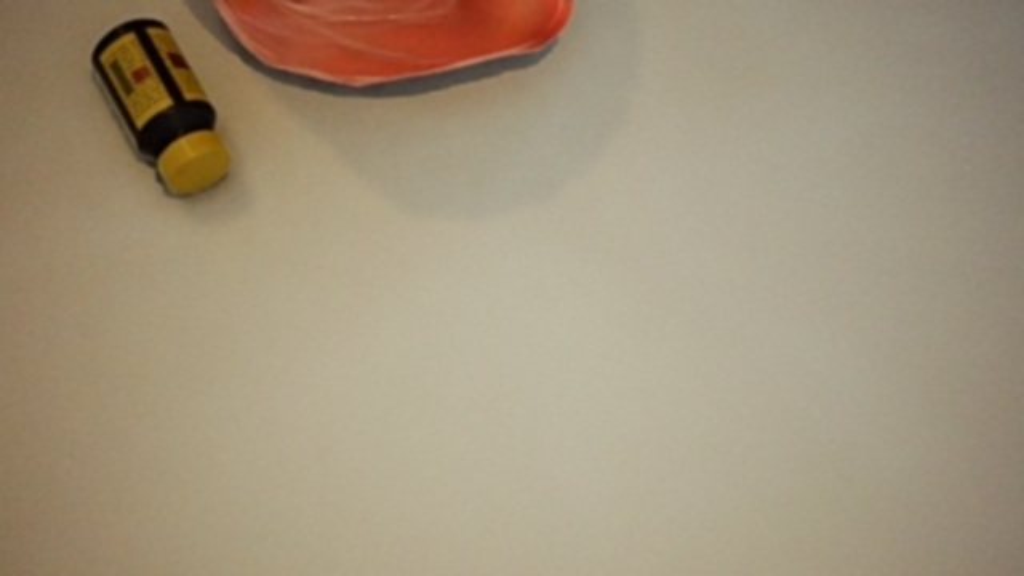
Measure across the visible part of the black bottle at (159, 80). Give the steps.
Actual size ≈ 5.1 cm
Edge pixels: (113, 106), (188, 65)
Size in the image = √((188 - 113)² + (106 - 65)²) = 85 px
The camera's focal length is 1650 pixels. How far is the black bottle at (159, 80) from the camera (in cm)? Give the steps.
Distance = focal length × actual size / size in the image = 1650 × 5.1 / 85 = 99.0 cm
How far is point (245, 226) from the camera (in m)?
1.004
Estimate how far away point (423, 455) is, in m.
0.952
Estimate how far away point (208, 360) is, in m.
0.963
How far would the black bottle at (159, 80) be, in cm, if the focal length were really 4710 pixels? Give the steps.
Distance = focal length × actual size / size in the image = 4710 × 5.1 / 85 = 282.6 cm
